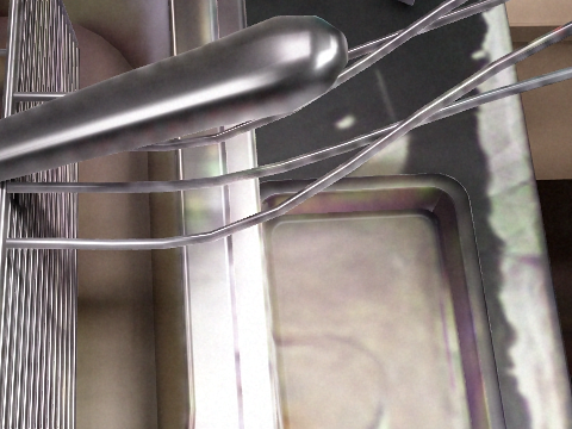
(1) Now find how far the wire fry basket seen at (45, 341) is from the surface at (238, 259). (in inches)
Solution: 2.5 in.
(2) From where the camera stands, is the wire fry basket seen at (45, 341) or the surface at (501, 175) closer?
Solution: The wire fry basket seen at (45, 341).
(3) closer to camera: the surface at (517, 275) or the surface at (238, 259)?
Solution: The surface at (238, 259).
(4) Camera distance of the surface at (557, 274), in inches?
Solution: 58.4 in.
(5) how far is the surface at (543, 254) from the surface at (501, 74) in real life
(in inches)
Solution: 3.3 in.
(6) Quick check: how far is the surface at (557, 274) from the surface at (528, 268), in inches?
Solution: 37.8 in.
(7) camera to the surface at (501, 74) distance pls
(in inches)
Solution: 22.9 in.
(8) How far is the surface at (517, 275) located from the surface at (501, 175), in inches?
Solution: 1.8 in.
